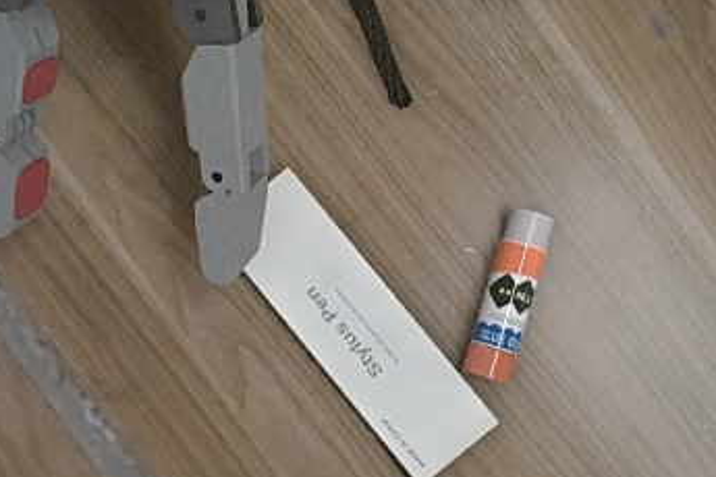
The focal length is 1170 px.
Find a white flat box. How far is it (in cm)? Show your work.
Position in the image: (434, 430)
Edges: (315, 358), (393, 294)
Size in pixels = sqrt((393 - 315)**2 + (358 - 294)**2) = 101 px
True size ~ 5.8 cm
Depth = focal length * true size / size in pixels = 1170 * 5.8 / 101 = 67.2 cm
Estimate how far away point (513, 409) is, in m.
0.676
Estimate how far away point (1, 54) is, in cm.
56.6
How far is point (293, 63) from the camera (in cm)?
69.0
